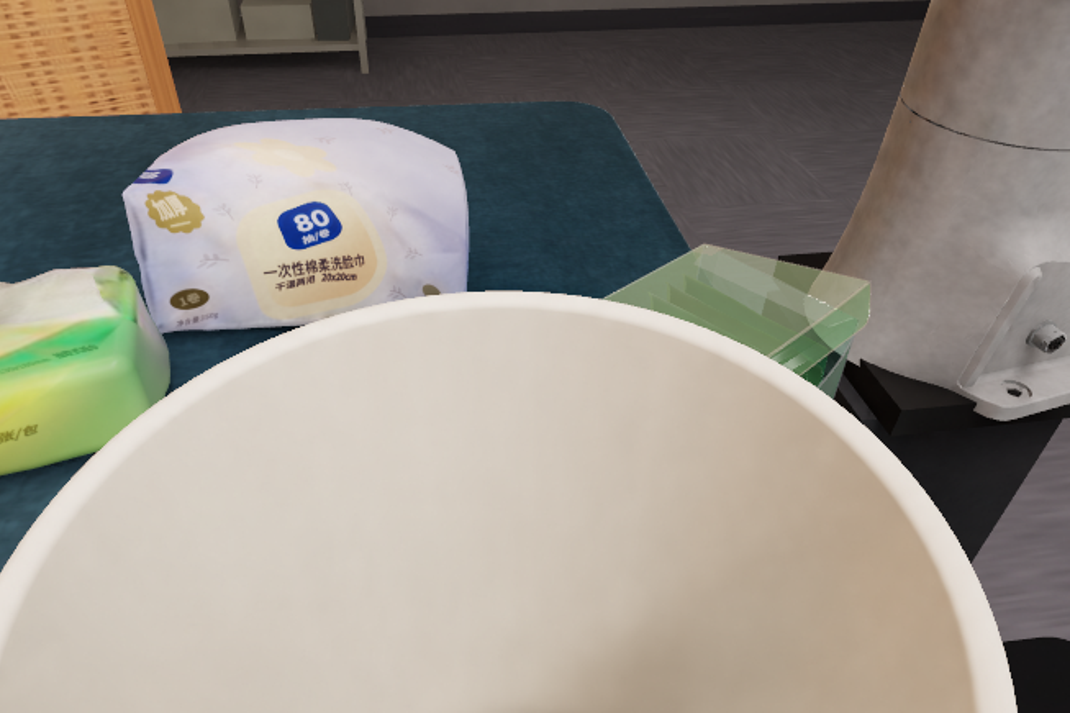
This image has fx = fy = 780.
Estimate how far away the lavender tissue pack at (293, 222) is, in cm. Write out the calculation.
Real size ≈ 19.9 cm
Endpoints: (133, 238), (466, 205)
Apparent size = sqrt((466 - 133)^2 + (238 - 205)^2) = 335 px
Depth = focal length * real size / apparent size = 780 * 19.9 / 335 = 46.3 cm
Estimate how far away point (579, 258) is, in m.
0.588
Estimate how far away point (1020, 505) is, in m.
1.423
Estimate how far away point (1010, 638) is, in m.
1.212
